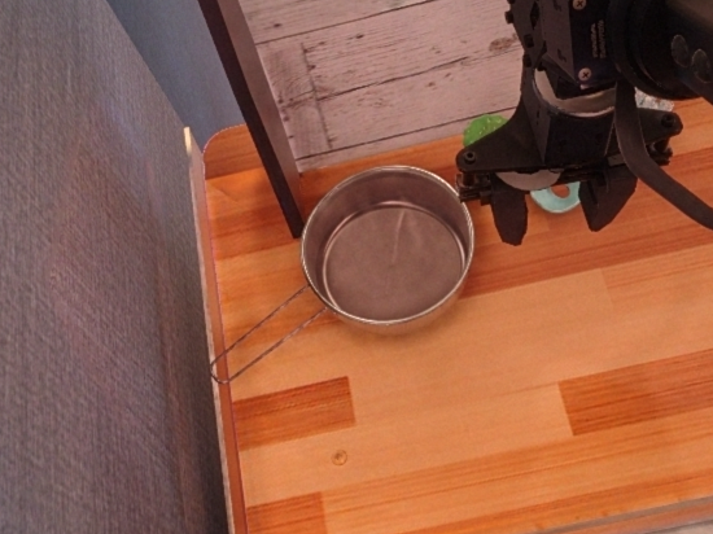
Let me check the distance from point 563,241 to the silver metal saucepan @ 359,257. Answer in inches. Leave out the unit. 4.5
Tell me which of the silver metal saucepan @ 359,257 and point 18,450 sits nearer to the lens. point 18,450
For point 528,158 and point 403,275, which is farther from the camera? point 403,275
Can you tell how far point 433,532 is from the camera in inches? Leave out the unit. 20.0
